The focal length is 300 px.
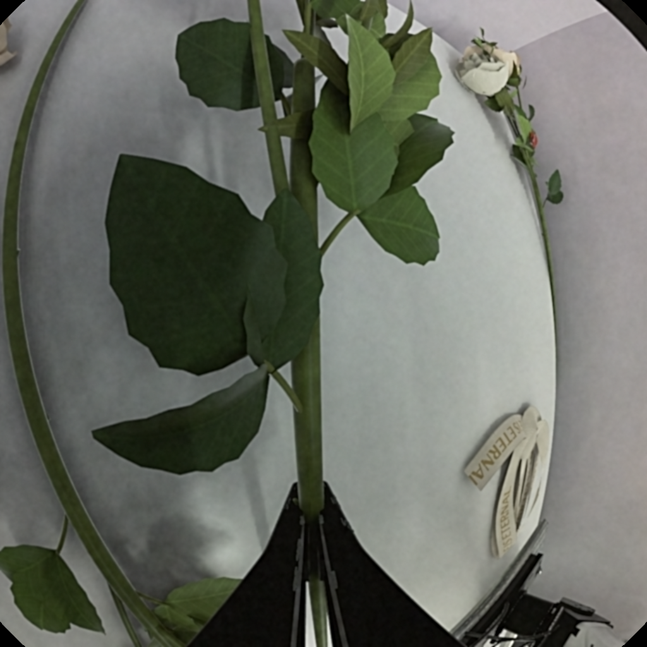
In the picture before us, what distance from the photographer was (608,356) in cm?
27.8

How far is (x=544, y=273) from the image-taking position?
0.30 meters

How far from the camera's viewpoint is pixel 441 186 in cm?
18.2

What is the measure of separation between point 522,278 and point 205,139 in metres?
0.28

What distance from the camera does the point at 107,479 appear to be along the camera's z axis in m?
0.08

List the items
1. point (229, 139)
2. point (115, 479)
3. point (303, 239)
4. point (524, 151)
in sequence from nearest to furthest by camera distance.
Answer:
point (303, 239), point (115, 479), point (229, 139), point (524, 151)

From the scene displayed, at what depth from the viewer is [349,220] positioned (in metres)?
0.07

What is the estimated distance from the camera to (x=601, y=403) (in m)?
0.29

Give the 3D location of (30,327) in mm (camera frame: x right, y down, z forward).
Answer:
(-95, 1, 66)

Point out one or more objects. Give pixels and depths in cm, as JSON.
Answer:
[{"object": "beige ribbon", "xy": [480, 469], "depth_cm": 17.9}, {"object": "rose spray", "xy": [187, 601], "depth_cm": 6.7}]

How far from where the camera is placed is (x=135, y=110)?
84 millimetres

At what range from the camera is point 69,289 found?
7.5cm

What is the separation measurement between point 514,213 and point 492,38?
305 millimetres

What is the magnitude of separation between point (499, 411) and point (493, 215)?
165 mm

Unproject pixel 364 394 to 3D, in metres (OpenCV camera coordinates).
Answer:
(0.019, 0.033, 0.136)

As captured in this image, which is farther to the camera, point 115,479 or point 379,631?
point 115,479

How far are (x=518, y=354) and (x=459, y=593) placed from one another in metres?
0.25

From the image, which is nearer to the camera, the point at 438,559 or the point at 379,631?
the point at 379,631
